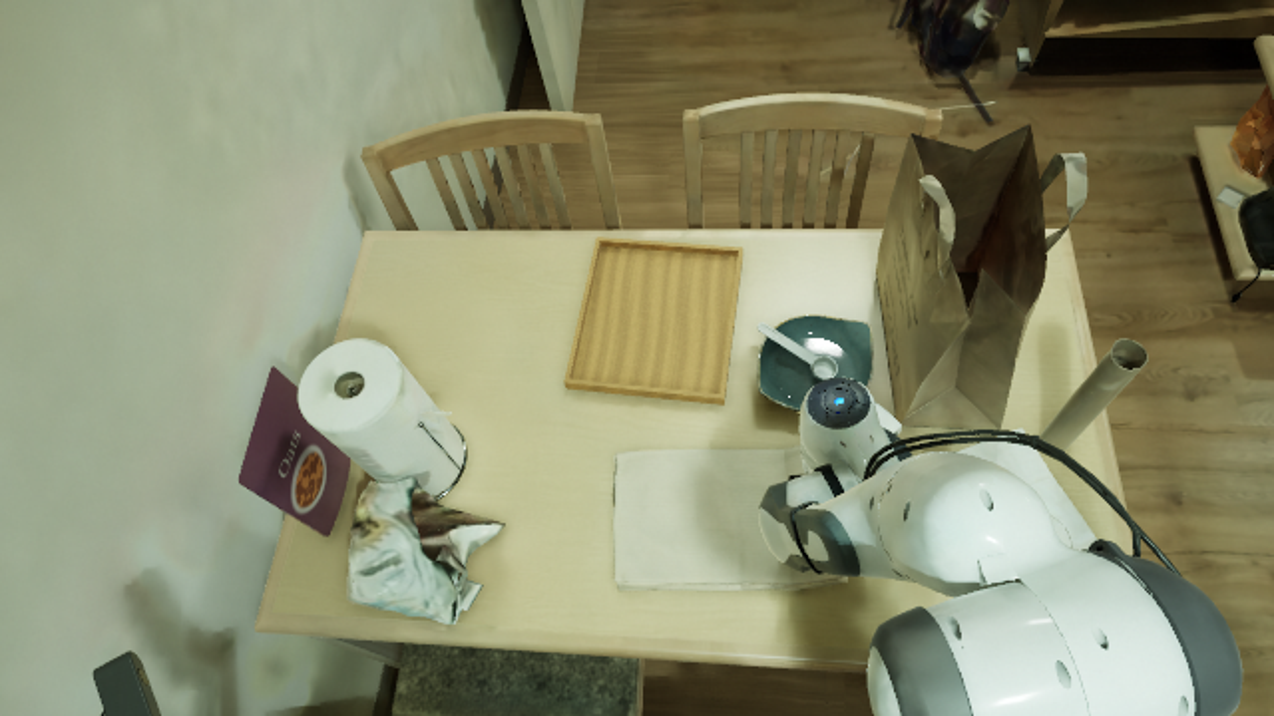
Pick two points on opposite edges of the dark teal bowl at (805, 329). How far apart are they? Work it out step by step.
Actual size ≈ 16.5 cm
Opposite edges: (776, 326), (873, 356)
Size in the image = √((873 − 776)² + (356 − 326)²) = 102 px
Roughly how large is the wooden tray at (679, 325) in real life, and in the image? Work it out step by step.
Actual size ≈ 25.1 cm
Opposite edges: (587, 310), (728, 325)
Size in the image = √((728 − 587)² + (325 − 310)²) = 142 px
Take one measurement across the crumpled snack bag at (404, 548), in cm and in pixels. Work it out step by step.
Actual size ≈ 18.2 cm
Opposite edges: (350, 528), (467, 571)
Size in the image = √((467 − 350)² + (571 − 528)²) = 125 px
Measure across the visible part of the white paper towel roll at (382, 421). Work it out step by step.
Actual size ≈ 13.8 cm
Opposite edges: (348, 456), (419, 385)
Size in the image = √((419 − 348)² + (456 − 385)²) = 100 px
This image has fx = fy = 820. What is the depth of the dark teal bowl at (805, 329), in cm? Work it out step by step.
Depth = focal length × actual size ÷ size in the image = 820 × 16.5 ÷ 102 = 132.6 cm
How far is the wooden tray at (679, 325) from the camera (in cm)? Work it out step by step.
Depth = focal length × actual size ÷ size in the image = 820 × 25.1 ÷ 142 = 144.9 cm
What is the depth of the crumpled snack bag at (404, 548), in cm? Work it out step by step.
Depth = focal length × actual size ÷ size in the image = 820 × 18.2 ÷ 125 = 119.4 cm
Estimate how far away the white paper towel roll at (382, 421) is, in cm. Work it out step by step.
Depth = focal length × actual size ÷ size in the image = 820 × 13.8 ÷ 100 = 113.2 cm
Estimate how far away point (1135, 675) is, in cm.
47.0
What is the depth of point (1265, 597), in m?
1.833
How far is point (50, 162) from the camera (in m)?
0.951
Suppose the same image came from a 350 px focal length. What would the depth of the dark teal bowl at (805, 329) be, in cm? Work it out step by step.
Depth = focal length × actual size ÷ size in the image = 350 × 16.5 ÷ 102 = 56.6 cm
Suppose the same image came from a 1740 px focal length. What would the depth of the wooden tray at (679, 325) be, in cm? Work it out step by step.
Depth = focal length × actual size ÷ size in the image = 1740 × 25.1 ÷ 142 = 307.6 cm
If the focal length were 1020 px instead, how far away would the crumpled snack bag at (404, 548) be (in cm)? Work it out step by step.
Depth = focal length × actual size ÷ size in the image = 1020 × 18.2 ÷ 125 = 148.5 cm
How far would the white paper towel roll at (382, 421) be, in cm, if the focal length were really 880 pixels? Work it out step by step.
Depth = focal length × actual size ÷ size in the image = 880 × 13.8 ÷ 100 = 121.4 cm
